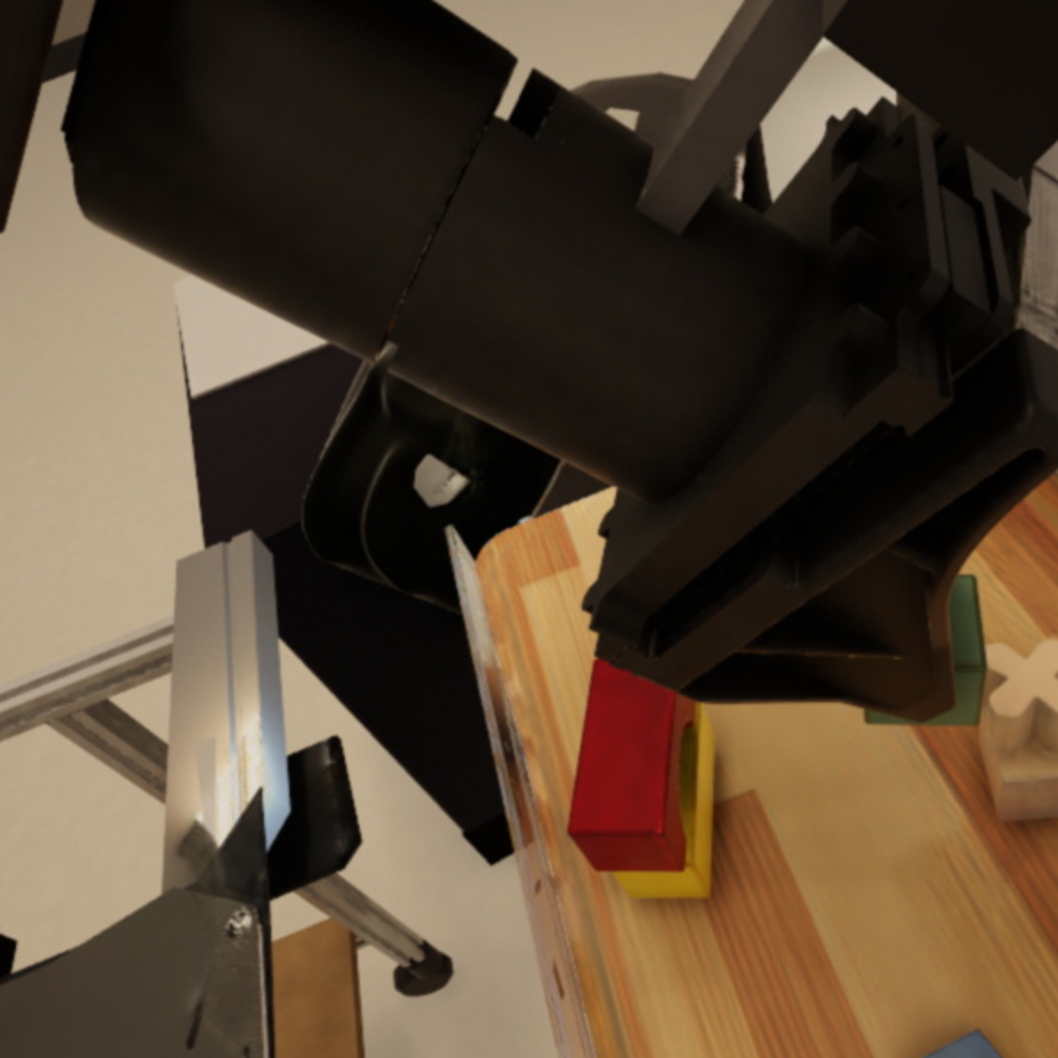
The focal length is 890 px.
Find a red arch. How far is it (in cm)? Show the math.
Location: (629, 823)
Opposite edges: (576, 763), (678, 770)
Apparent size = √((678 − 576)² + (770 − 763)²) = 102 px
Actual size ≈ 3.1 cm
Depth = focal length × actual size / apparent size = 890 × 3.1 / 102 = 27.0 cm
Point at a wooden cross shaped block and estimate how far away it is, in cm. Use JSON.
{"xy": [1044, 714], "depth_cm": 25.8}
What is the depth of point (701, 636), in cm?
17.2
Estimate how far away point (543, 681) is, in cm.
37.0
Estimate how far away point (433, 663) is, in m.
0.693
